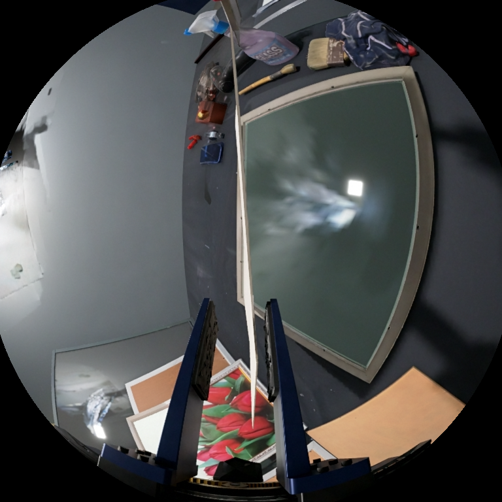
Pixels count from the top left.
Which direction along the image's vertical axis must the gripper shift to point at the wide brush located at x=325, y=60?
Answer: up
In a straight line, how far is the small thin paintbrush located at x=291, y=69 from the fingertips in centimetres? Leave out the unit.
Answer: 41.1
What planar nudge makes the fingers point straight at the green glass pane located at x=325, y=155 in centimetres?
Answer: 11.9 right and 9.9 up
Lining up with point x=274, y=48 — what's the left/right and up/down move for the gripper in centimetres?
Answer: 5.1 right and 33.5 up
What is the depth gap between the gripper fingertips and the green glass pane located at x=325, y=155, along the approach direction only in centimetres? Leave out the unit.
Answer: 20.0
Does the end effector need a leftward or rightward shift to align with the wide brush located at x=325, y=60?
Answer: right
For a straight-on approach to point x=427, y=221, what lateral and vertical repositioning does the gripper need first in centimetres?
Answer: 20.7 right and 4.8 up
Does point x=423, y=251 sit on the left-hand side of the gripper in this picture? Return a boolean.
Answer: false
